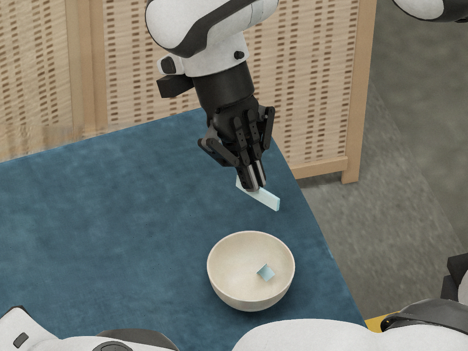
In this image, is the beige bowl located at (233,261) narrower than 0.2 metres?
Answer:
Yes.
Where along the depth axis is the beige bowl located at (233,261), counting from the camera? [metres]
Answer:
2.80
